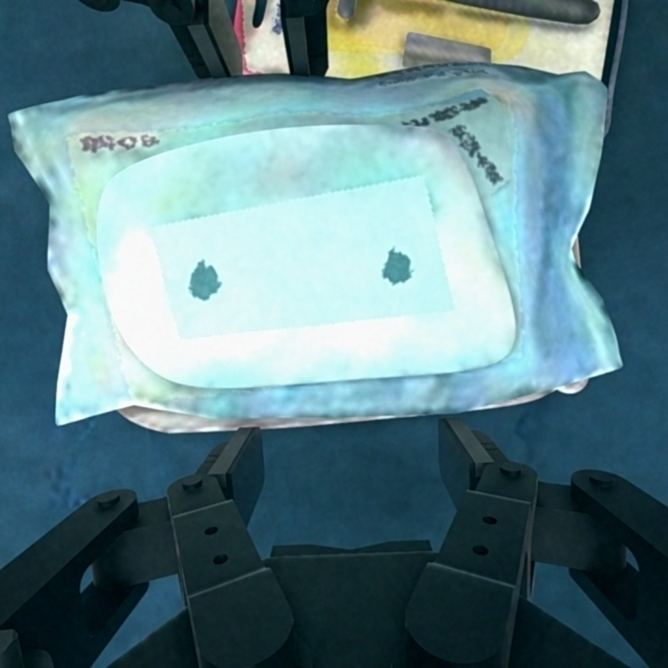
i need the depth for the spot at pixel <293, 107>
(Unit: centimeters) Its depth is about 13.3 cm.
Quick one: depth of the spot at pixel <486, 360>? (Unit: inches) 5.1 in.
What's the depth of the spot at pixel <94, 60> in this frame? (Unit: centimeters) Approximately 22.8 cm.
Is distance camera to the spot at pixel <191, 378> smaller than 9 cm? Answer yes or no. no
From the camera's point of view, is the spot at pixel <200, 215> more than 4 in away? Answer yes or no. yes
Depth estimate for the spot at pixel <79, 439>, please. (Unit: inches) Depth: 8.5 in.
